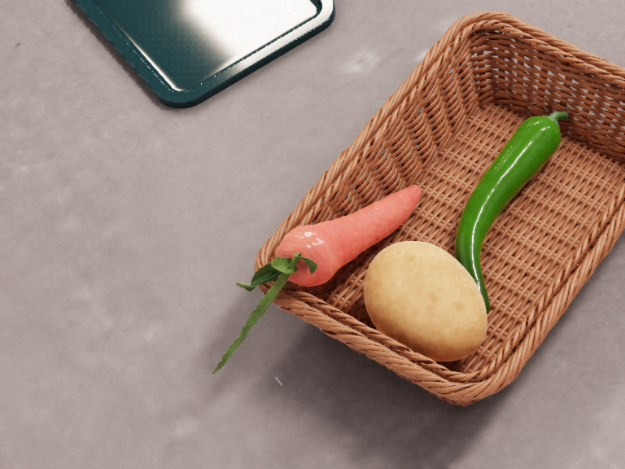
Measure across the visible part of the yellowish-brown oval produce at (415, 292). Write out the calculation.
Real size ≈ 9.0 cm
Edge pixels: (369, 266), (485, 333)
Size in the image = √((485 - 369)² + (333 - 266)²) = 134 px
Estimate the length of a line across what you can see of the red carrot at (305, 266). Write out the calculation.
Real size ≈ 3.9 cm
Edge pixels: (283, 238), (319, 284)
Size in the image = √((319 - 283)² + (284 - 238)²) = 58 px
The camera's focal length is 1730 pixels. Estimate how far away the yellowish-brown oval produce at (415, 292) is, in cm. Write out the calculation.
Distance from the camera = focal length · real size / size in the image = 1730 · 9.0 / 134 = 116.2 cm
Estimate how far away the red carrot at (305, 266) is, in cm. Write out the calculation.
Distance from the camera = focal length · real size / size in the image = 1730 · 3.9 / 58 = 116.3 cm
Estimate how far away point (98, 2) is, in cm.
139.1
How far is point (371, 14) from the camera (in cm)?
136.5
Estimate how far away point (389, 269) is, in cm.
114.1
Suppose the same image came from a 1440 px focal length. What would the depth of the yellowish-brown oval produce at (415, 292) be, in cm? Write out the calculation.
Distance from the camera = focal length · real size / size in the image = 1440 · 9.0 / 134 = 96.7 cm
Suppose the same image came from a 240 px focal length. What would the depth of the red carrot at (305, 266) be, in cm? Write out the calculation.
Distance from the camera = focal length · real size / size in the image = 240 · 3.9 / 58 = 16.1 cm
